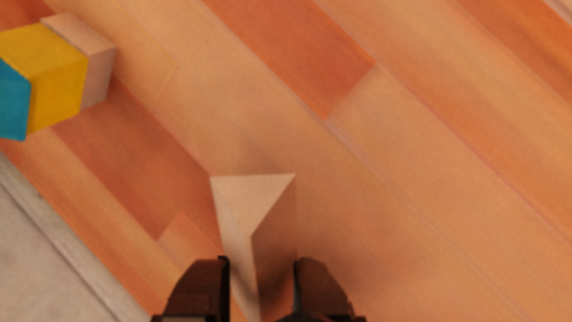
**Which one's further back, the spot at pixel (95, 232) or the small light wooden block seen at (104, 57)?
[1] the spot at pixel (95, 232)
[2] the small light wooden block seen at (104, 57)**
1

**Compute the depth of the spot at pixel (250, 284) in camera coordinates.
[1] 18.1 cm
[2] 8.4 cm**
1

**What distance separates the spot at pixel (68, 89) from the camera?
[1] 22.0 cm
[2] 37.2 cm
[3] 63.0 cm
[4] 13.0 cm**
1

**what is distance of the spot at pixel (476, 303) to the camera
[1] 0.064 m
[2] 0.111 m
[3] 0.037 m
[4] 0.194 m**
4

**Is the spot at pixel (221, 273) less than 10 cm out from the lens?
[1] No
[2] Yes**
1

